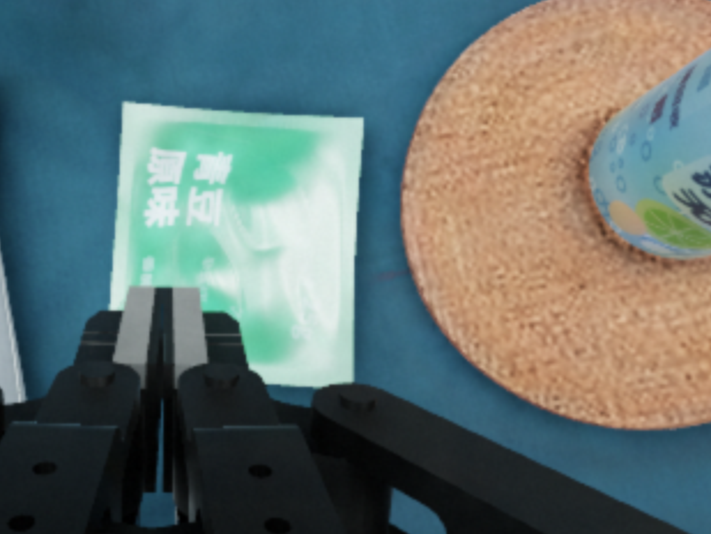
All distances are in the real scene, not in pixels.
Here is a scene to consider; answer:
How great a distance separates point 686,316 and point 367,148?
0.396 feet

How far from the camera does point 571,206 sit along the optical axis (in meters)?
0.302

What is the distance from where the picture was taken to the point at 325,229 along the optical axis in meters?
0.288

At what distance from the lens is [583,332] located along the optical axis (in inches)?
11.71

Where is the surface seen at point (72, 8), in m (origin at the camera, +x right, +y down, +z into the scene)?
(-0.109, -0.100, 0.295)

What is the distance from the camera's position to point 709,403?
0.983ft

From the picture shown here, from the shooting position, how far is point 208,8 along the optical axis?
30.2cm

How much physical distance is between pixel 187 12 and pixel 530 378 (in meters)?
0.181

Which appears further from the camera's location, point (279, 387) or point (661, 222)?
point (279, 387)

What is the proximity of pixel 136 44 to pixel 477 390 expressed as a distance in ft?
0.581

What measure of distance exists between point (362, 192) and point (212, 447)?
0.723 ft

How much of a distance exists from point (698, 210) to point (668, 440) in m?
0.094

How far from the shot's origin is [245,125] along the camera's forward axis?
291 mm

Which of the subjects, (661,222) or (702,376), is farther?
(702,376)

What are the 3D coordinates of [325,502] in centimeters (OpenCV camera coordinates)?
(-0.3, 2.3, 8.0)

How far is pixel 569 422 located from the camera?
301 millimetres

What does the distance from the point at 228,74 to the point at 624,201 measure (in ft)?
0.463

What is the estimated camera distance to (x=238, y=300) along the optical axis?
0.283 m

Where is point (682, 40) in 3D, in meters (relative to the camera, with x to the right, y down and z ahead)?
(0.111, -0.080, 0.314)

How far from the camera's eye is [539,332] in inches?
11.63
